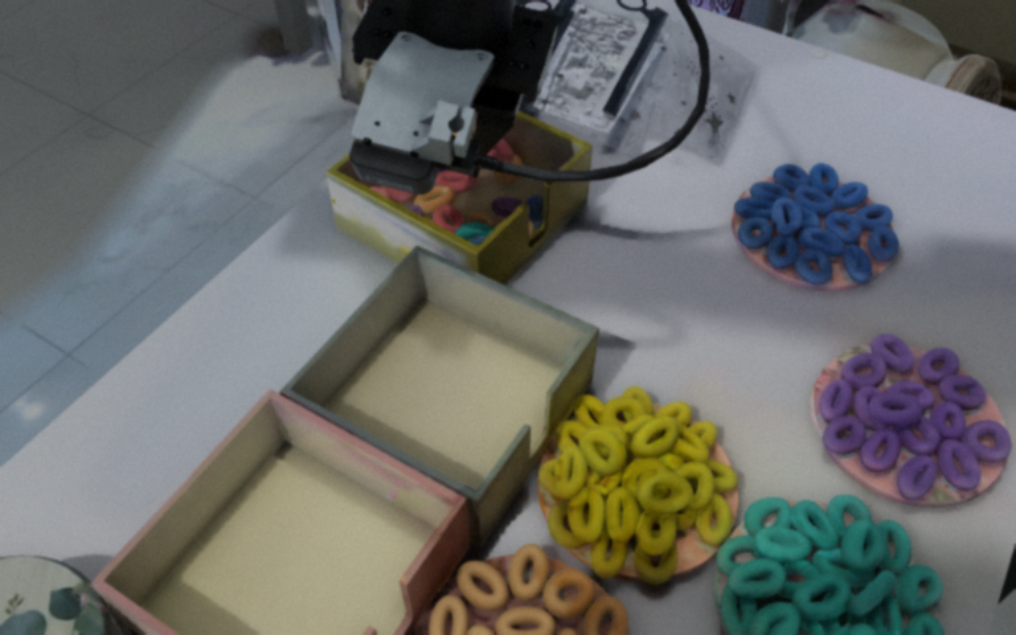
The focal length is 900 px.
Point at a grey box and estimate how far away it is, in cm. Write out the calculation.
Position in the image: (471, 402)
Opposite edges: (363, 302), (547, 445)
Size in the image = sqrt((547 - 363)^2 + (445 - 302)^2) = 233 px
Actual size ≈ 12.3 cm
Depth = focal length * actual size / size in the image = 900 * 12.3 / 233 = 47.5 cm
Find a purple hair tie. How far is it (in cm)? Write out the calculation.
Position in the image: (859, 439)
Opposite edges: (822, 434), (866, 434)
Size in the image = 866 - 822 = 44 px
Actual size ≈ 2.2 cm
Depth = focal length * actual size / size in the image = 900 * 2.2 / 44 = 45.0 cm
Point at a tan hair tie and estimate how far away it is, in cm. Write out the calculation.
Position in the image: (582, 605)
Opposite edges: (545, 605), (592, 581)
Size in the image = sqrt((592 - 545)^2 + (605 - 581)^2) = 53 px
Actual size ≈ 2.4 cm
Depth = focal length * actual size / size in the image = 900 * 2.4 / 53 = 40.8 cm
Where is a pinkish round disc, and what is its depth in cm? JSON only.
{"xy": [761, 259], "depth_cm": 55.3}
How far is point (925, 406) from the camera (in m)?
0.477
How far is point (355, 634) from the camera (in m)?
0.402
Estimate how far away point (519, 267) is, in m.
0.553
